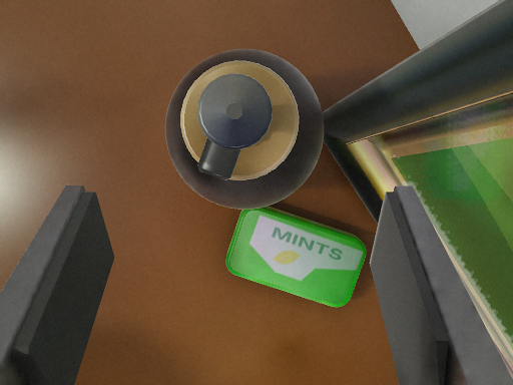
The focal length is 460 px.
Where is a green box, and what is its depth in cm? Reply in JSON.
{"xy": [327, 274], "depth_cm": 30.4}
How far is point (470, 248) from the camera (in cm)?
25.2
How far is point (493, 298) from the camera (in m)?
0.27
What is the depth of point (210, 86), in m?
0.11
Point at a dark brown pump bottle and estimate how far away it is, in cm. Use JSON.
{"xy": [269, 107], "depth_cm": 11.1}
